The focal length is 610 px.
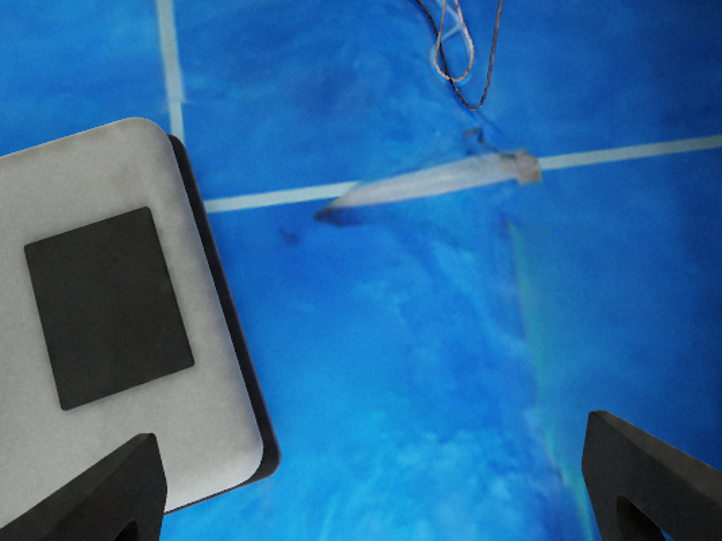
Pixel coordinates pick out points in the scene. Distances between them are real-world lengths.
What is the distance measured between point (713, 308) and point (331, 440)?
594 millimetres

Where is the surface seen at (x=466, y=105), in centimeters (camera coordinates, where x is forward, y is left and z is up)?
(96.4, -16.6, 26.0)

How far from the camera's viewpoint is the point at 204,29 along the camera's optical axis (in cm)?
100.9

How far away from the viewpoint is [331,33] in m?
1.009

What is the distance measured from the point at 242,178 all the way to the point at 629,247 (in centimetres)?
60.1

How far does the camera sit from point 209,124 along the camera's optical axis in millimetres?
968

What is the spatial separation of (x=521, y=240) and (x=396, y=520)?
1.445 ft

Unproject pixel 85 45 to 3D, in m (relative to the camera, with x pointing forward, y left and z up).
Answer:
(1.000, 0.448, 0.367)

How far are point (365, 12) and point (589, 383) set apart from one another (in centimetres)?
68.7

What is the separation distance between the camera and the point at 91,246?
2.340ft

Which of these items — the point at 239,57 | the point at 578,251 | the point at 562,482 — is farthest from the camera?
the point at 239,57

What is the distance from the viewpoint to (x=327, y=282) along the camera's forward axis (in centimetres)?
91.0

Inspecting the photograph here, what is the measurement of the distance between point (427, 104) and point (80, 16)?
590 millimetres

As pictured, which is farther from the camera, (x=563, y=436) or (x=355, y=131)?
(x=355, y=131)

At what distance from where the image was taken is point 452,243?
3.038ft

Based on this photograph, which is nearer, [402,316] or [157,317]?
[157,317]

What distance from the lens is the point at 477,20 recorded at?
101.6 cm

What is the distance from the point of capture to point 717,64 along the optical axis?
1002mm

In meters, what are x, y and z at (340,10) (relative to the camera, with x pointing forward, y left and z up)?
(1.019, 0.034, 0.434)

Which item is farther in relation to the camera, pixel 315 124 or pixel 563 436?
pixel 315 124

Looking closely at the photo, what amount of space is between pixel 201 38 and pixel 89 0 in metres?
0.202

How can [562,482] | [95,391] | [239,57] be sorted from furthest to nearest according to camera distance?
[239,57] > [562,482] > [95,391]

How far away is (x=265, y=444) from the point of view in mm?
756
